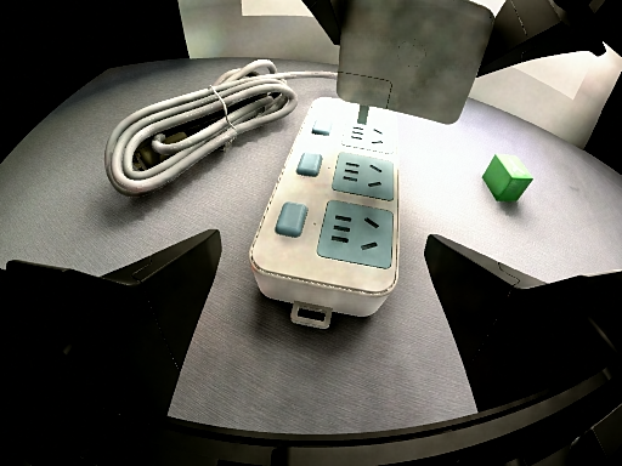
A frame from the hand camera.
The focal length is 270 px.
Comparing the white power strip at (345, 193) with the green cube at (505, 176), the nearer to the camera is the white power strip.
The range from the camera to the white plug adapter at (403, 55) is 11.1cm.
Judging by eye, the grey power strip cable at (298, 75) is 24.7cm from the camera.
Ranking the point at (355, 63) and the point at (445, 172) by depth, the farther comes out as the point at (445, 172).
The z-distance from the camera to the coiled power strip cable at (228, 112) is 22.0cm.
